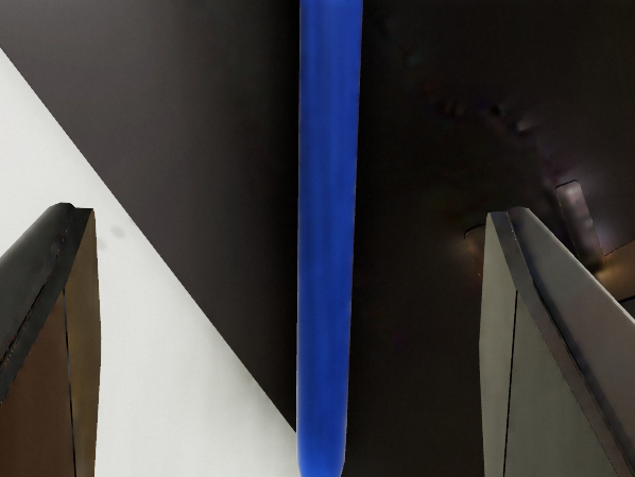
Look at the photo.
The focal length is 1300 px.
how much distance between gripper fingers and the blue spudger stick near [318, 358]
[A] 8.4cm [B] 5.4cm
B
You're looking through the wrist camera. How would you move to aim straight at the spot at [3, 79]?
[A] 3.1cm to the right / 0.9cm up [B] 3.1cm to the left / 0.9cm up
B
How far is the spot at [3, 79] beyond where the jaws currently end, along the gripper axis?
[A] 5.2cm [B] 11.2cm
A
